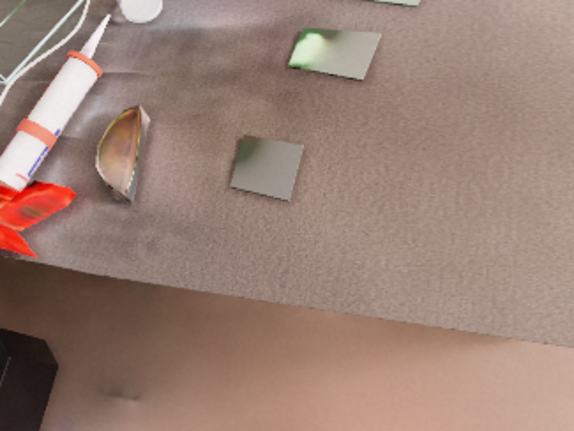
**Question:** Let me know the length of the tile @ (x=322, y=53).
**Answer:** 12.2 cm

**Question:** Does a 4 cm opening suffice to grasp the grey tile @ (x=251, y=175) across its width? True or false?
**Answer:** false

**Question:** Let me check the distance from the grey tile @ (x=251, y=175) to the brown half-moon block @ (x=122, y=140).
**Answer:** 18.7 cm

